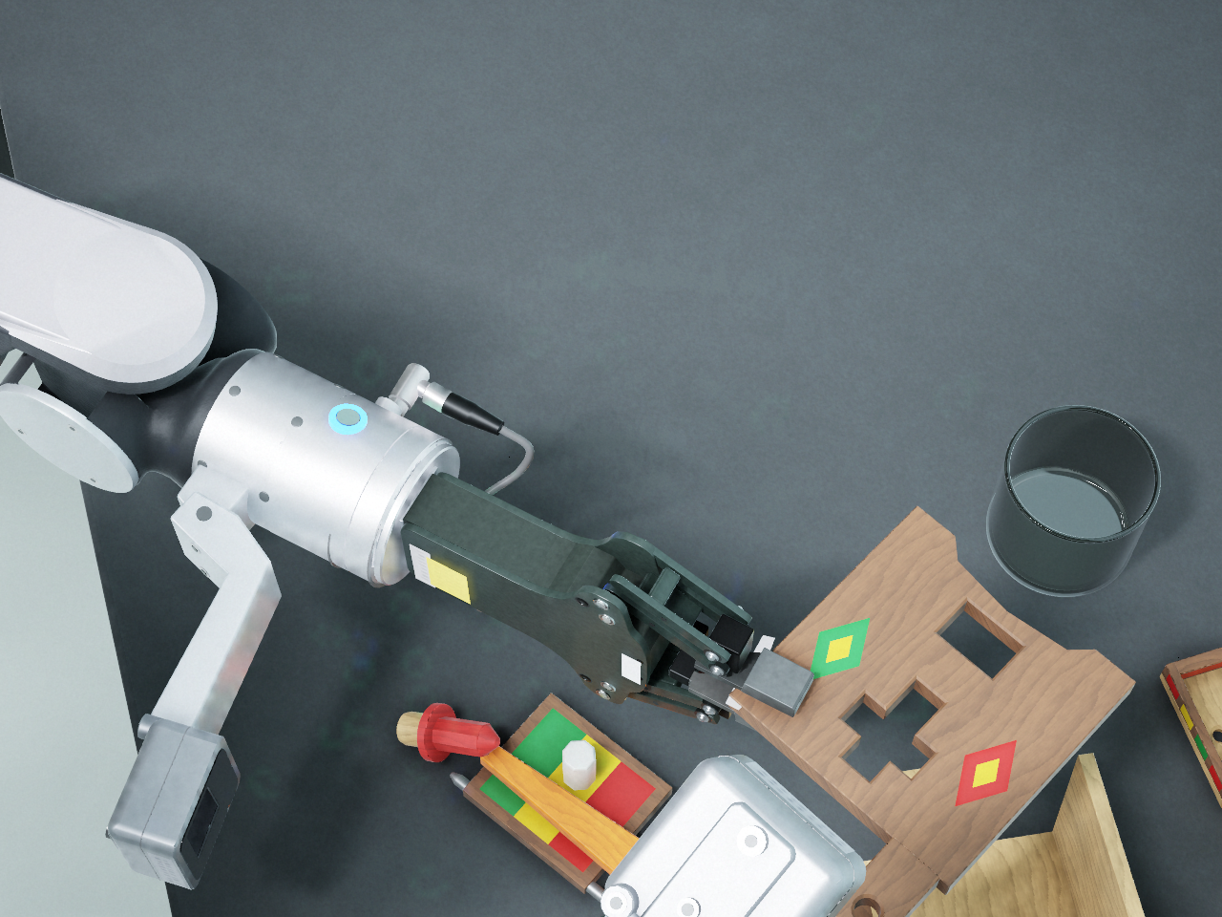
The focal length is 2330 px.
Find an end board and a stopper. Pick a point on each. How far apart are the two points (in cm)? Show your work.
End board: at (911, 607), depth ≈ 79.5 cm
Stopper: at (443, 737), depth ≈ 94.2 cm
Difference across the image ≈ 18.1 cm
Depth difference = 94.2 − 79.5 = 14.7 cm
Total distance = √(difference across the image² + depth difference²) = √(18.1² + 14.7²) = 23.3 cm
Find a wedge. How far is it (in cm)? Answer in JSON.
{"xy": [541, 793], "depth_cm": 93.6}
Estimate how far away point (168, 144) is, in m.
1.10
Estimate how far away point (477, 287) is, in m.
1.07
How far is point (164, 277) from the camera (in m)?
0.80
